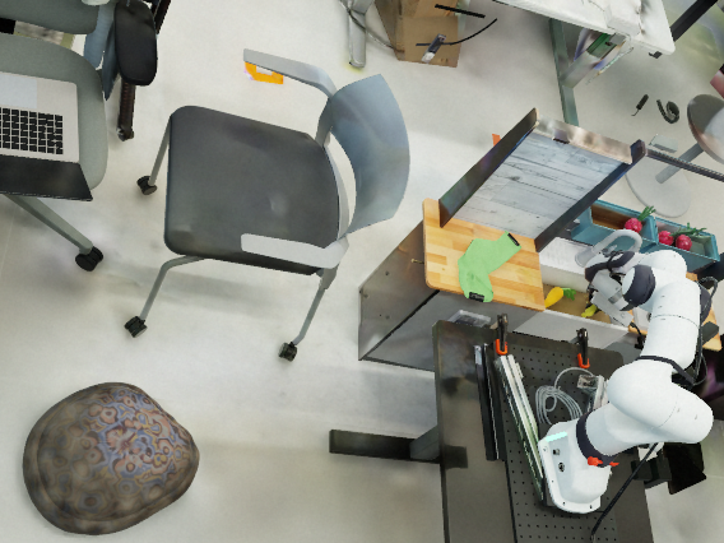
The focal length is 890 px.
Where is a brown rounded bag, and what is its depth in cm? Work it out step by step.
Pixel: (114, 441)
Edge pixels: (68, 396), (143, 521)
Size in the image = √((143 − 68)² + (521 − 396)²) = 146 px
Actual size ≈ 37.9 cm
Distance from the camera = focal length × actual size ÷ size in the image = 890 × 37.9 ÷ 146 = 231.0 cm
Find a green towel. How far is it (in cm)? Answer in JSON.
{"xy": [479, 260], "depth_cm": 258.2}
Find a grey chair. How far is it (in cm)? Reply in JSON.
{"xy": [222, 198], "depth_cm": 235.9}
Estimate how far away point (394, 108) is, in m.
2.396
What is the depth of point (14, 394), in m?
2.333
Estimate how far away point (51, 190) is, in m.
1.938
